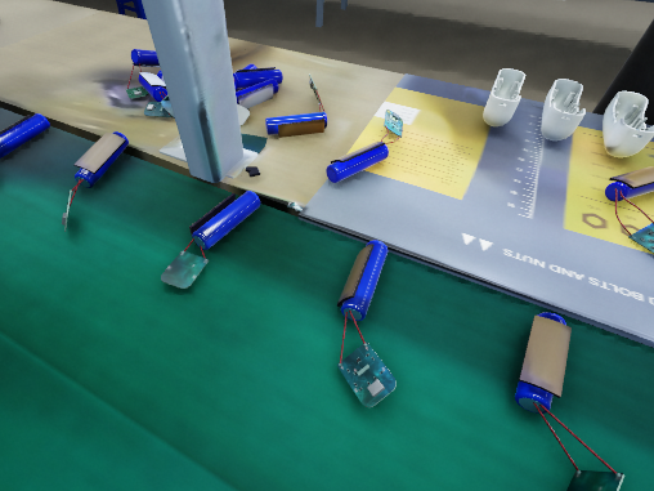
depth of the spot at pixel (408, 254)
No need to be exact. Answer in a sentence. Measured from the camera, the spot at pixel (408, 254) is 12 inches away.
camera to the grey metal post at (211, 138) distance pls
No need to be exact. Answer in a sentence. The grey metal post at (211, 138) lies at roughly 12 inches from the camera.
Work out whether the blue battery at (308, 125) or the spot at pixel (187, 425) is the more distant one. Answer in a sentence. Comparing the blue battery at (308, 125) with the spot at pixel (187, 425), the object at greater depth is the blue battery at (308, 125).
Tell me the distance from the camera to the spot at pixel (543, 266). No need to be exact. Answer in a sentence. The spot at pixel (543, 266) is at a depth of 12 inches.
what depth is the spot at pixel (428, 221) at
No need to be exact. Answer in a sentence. The photo places the spot at pixel (428, 221) at a depth of 13 inches.
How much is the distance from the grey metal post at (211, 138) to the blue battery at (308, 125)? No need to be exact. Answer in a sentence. A string stretched from the grey metal post at (211, 138) to the blue battery at (308, 125) would measure 5 inches.
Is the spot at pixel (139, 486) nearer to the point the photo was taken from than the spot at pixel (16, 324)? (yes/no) Yes
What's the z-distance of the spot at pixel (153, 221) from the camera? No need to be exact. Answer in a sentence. From where the picture was taken, the spot at pixel (153, 221) is about 12 inches away.
